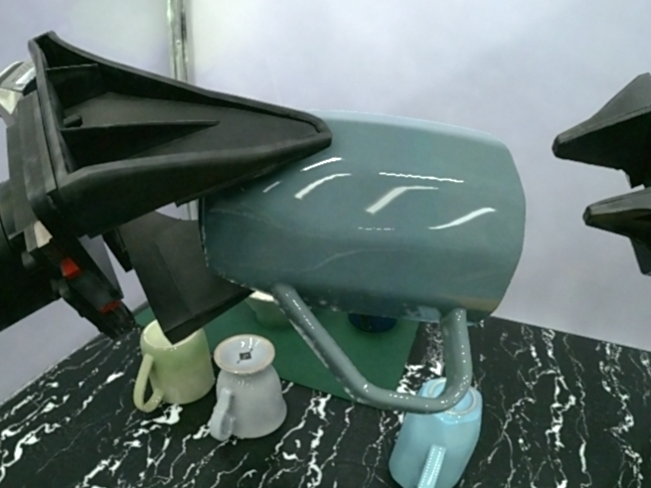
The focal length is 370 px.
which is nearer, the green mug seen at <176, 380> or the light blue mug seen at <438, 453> The light blue mug, I think.
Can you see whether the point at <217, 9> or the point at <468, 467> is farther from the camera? Probably the point at <217, 9>.
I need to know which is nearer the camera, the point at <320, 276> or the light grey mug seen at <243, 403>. The point at <320, 276> is in front.
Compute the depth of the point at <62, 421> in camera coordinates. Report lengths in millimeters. Around 357mm.
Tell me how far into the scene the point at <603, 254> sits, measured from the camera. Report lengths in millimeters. 547mm, roughly.
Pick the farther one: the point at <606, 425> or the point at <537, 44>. The point at <537, 44>, I'd say.
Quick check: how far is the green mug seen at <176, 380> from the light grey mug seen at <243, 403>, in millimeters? The distance is about 99mm.
